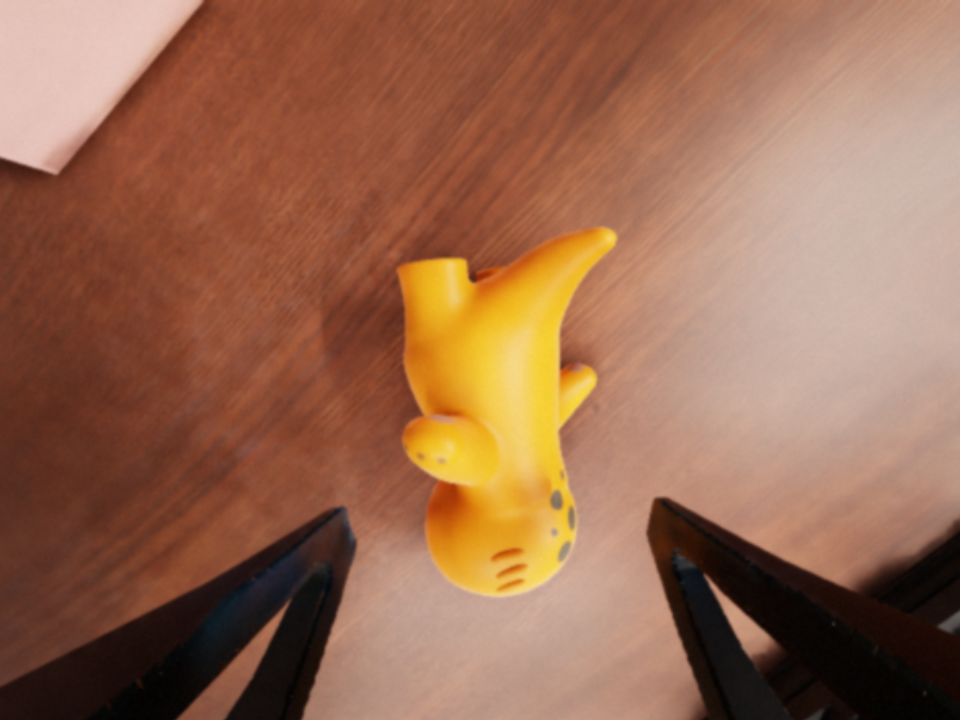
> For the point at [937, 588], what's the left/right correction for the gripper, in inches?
Right: 9.7 in.
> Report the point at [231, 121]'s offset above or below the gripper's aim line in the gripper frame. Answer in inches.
Up: 4.6 in.
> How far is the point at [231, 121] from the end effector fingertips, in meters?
~0.192 m.
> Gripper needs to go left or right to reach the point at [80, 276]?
Left.
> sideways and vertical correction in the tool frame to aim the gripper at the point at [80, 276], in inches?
Left: 7.3 in, up: 2.3 in.
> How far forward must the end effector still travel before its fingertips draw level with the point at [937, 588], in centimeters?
~4.2 cm.
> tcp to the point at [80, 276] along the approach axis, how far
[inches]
~3.7 in.
